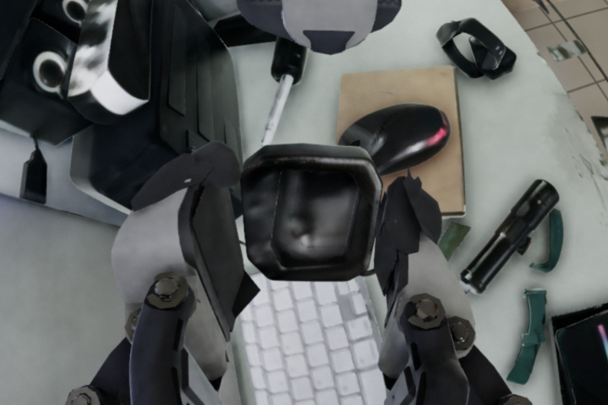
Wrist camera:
Give me the side offset to the rectangular block near <101, 48>, measured from the fingertips. Answer in inches. Format: JSON Count right as positive.
=> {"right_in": -6.0}
How far is the green watch strap near <534, 336> laterally from where the fingertips are? Answer in inches. Format: JSON Use signs: + is right.
=> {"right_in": 6.6}
What's the approach distance from the fingertips to the green watch strap near <534, 336>? Answer in inches. Format: JSON
=> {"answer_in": 0.6}
How much does the wrist need to advance for the fingertips to be even with the rectangular block near <101, 48>? Answer in inches. Format: JSON
=> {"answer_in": 6.2}
